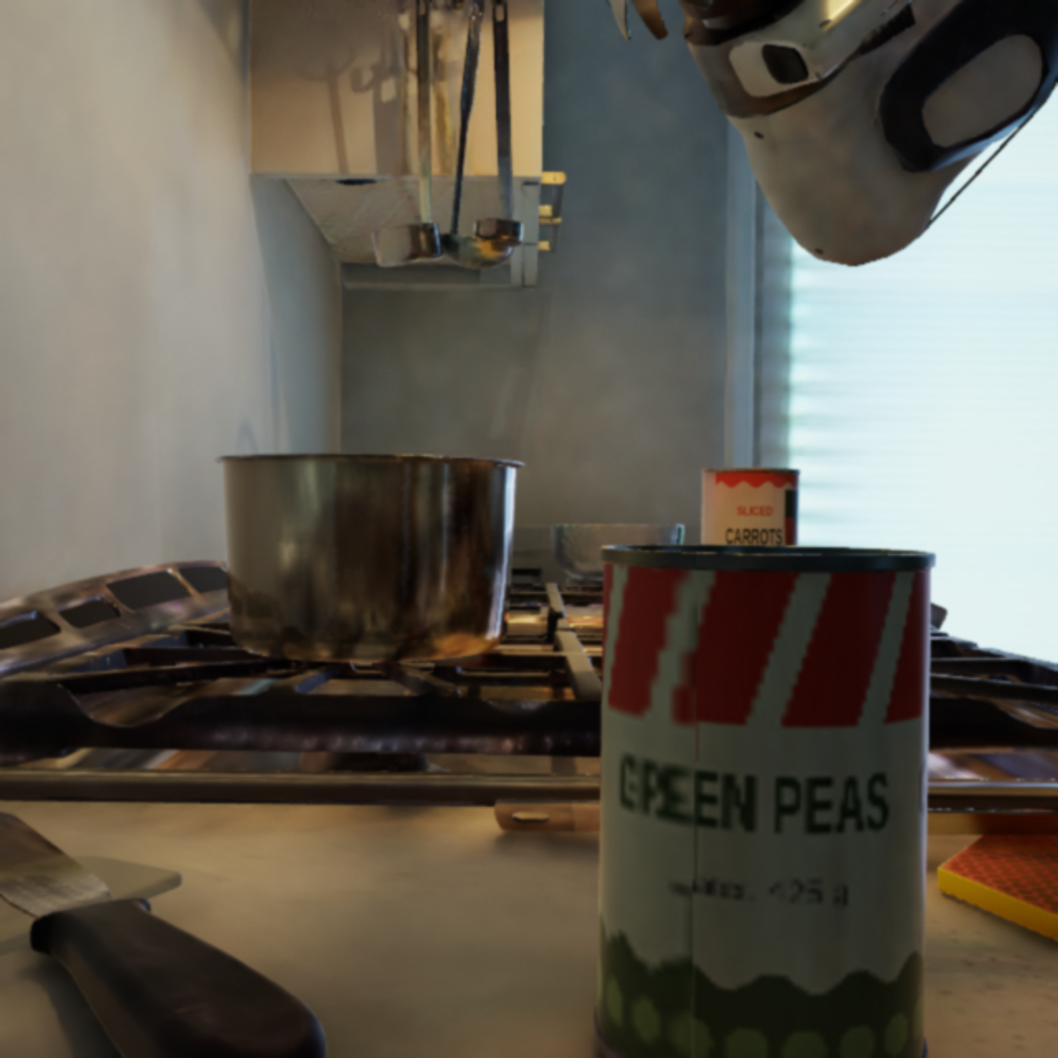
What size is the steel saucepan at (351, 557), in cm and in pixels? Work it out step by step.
Actual size ≈ 14.9 cm
Edges: (226, 557), (512, 557)
Apparent size = 512 - 226 = 286 px
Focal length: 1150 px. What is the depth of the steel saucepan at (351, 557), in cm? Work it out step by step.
Distance = focal length · actual size / apparent size = 1150 · 14.9 / 286 = 59.9 cm
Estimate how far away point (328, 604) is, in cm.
56.5
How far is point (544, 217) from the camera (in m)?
1.594
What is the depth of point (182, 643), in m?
0.725
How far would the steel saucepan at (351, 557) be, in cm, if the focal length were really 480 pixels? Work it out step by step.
Distance = focal length · actual size / apparent size = 480 · 14.9 / 286 = 25.0 cm
